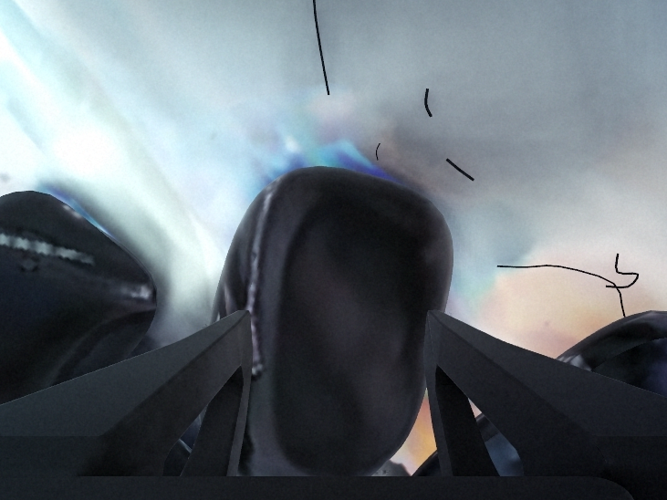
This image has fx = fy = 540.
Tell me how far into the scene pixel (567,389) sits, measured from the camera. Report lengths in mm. 69mm
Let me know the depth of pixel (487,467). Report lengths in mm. 105mm
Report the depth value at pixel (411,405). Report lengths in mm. 212mm
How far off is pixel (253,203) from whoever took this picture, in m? 0.194m
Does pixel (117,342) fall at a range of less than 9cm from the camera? no
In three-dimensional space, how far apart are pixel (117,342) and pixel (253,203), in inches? 2.9in
